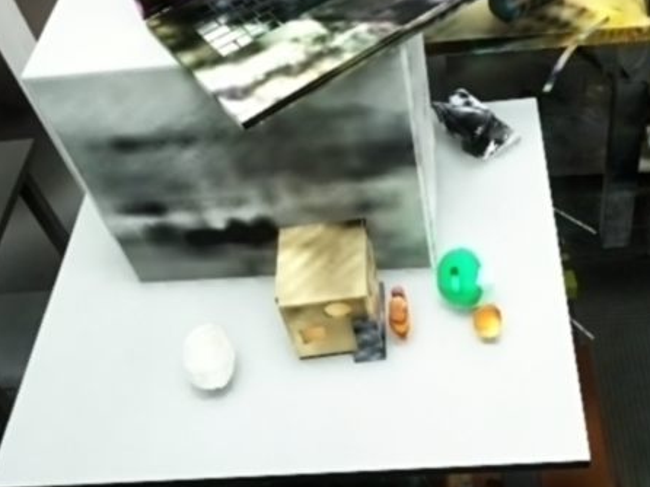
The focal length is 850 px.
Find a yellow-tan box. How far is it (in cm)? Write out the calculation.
Location: (331, 260)
Endpoints: (320, 224), (337, 355)
Size in the image = sqrt((337 - 320)^2 + (355 - 224)^2) = 132 px
Real size: about 18.6 cm
Distance = focal length * real size / size in the image = 850 * 18.6 / 132 = 119.8 cm
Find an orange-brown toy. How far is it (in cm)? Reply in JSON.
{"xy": [398, 327], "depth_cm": 115.6}
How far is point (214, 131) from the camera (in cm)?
108.5
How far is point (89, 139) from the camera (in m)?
1.110
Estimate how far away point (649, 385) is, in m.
1.789
